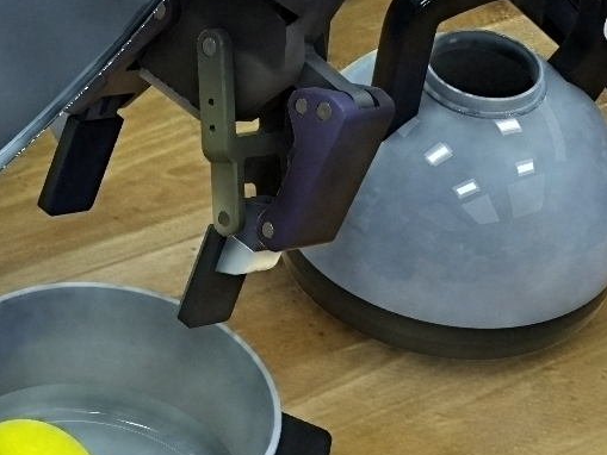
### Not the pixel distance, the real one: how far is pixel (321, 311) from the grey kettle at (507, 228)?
That's roughly 0.09 m.

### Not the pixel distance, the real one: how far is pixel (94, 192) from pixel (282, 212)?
That's roughly 0.11 m.

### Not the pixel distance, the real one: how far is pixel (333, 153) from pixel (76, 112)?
That's roughly 0.11 m.

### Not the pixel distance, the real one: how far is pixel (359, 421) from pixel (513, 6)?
That's roughly 0.29 m.

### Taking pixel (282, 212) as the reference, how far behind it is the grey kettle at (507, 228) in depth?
The grey kettle at (507, 228) sits 0.17 m further back.

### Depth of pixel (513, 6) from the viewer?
Roughly 1.51 m.

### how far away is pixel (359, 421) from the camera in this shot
Roughly 1.29 m.

